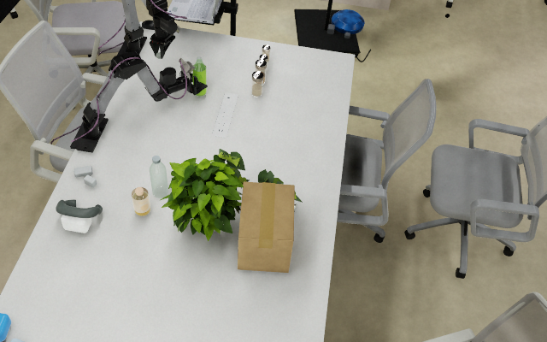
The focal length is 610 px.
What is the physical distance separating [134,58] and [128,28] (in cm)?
49.7

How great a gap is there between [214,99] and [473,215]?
1.356 metres

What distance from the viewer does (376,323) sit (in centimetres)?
306.3

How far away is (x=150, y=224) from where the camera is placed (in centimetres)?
246.3

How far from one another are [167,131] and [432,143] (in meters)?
1.868

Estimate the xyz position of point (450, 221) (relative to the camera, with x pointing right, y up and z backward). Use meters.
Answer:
(0.978, -0.280, -3.336)

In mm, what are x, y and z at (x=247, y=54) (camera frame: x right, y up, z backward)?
(-137, 615, -3188)

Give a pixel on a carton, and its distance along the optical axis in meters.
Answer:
[261,207], 2.270 meters

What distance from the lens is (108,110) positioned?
9.381ft

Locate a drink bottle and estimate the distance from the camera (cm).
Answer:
[144,208], 244.4 cm

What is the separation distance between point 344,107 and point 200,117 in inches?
27.88

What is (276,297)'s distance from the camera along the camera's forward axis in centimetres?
228.9

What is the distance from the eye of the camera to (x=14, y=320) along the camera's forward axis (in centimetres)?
216.4

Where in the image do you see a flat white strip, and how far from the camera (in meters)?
[220, 130], 2.822 meters

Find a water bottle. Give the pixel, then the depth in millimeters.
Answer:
[155, 176], 2435 millimeters

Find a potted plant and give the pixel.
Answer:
(207, 192)

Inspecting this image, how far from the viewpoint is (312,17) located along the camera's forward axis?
4.556 metres

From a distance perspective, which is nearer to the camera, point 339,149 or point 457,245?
point 339,149

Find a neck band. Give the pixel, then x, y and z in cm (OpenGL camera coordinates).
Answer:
(73,221), at (-77.8, -19.5, -235.9)

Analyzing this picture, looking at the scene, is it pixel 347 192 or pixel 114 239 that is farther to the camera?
pixel 347 192

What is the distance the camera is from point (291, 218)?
2246mm

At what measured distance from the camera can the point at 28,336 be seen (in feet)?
6.984
